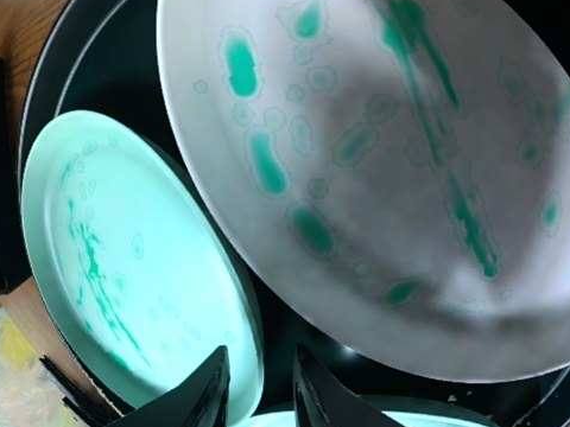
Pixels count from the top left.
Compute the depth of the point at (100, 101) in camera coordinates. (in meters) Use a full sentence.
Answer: The point at (100, 101) has a depth from the camera of 0.10 m.
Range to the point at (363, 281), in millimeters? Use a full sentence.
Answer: The estimated depth of the point at (363, 281) from the camera is 81 mm.
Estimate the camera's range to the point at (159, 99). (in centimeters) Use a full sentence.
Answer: From the lens, the point at (159, 99) is about 9 cm away.
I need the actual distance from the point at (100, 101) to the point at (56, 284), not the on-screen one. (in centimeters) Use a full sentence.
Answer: The straight-line distance between the point at (100, 101) and the point at (56, 284) is 14 cm.
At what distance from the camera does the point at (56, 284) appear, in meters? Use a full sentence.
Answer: In camera coordinates, the point at (56, 284) has a depth of 0.14 m.
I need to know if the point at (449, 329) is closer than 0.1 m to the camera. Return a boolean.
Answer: True
